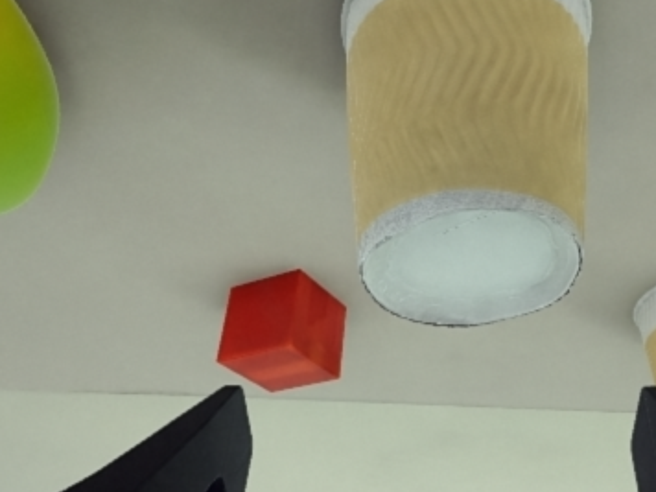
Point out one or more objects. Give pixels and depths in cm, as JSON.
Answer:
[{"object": "red block", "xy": [269, 312], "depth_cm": 30.9}, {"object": "paper cup", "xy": [422, 61], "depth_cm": 15.3}]

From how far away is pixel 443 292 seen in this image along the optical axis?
0.168 meters

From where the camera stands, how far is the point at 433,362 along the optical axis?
384mm

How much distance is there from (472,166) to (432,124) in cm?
1.4

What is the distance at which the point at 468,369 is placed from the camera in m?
0.388

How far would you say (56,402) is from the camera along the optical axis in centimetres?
47.8

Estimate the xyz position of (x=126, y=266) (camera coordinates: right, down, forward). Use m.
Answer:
(-0.087, 0.010, 0.326)

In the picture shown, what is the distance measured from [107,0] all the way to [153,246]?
0.124m

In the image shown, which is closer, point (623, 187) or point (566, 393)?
point (623, 187)

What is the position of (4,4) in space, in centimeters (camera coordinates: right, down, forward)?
(-7.7, -5.9, 18.8)

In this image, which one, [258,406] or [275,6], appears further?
[258,406]

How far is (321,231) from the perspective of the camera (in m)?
0.288

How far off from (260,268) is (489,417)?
0.220m

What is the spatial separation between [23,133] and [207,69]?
2.13 inches

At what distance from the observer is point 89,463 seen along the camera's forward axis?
1.934 ft

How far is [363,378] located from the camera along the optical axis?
16.15 inches

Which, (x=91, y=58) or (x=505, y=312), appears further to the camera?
(x=91, y=58)

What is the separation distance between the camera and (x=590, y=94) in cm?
21.0
